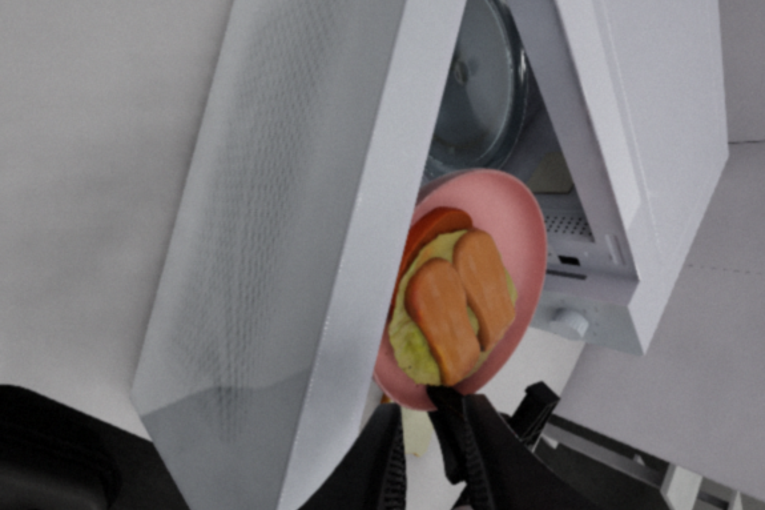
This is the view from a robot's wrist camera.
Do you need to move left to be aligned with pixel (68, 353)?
yes
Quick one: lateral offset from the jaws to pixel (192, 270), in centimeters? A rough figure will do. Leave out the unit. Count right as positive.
-16
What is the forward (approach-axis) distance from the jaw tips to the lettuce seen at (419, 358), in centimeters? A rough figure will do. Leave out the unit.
21
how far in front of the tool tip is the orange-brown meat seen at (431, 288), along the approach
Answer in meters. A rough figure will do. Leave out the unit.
0.20
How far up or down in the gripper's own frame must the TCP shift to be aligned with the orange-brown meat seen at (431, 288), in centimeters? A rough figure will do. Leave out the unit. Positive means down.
3
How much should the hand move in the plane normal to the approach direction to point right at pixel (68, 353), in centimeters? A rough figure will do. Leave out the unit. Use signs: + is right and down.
[-27, 7]
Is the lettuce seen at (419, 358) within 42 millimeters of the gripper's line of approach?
no
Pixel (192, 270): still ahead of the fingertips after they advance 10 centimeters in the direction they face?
yes
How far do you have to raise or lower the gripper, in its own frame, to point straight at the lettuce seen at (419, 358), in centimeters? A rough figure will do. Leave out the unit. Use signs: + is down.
9
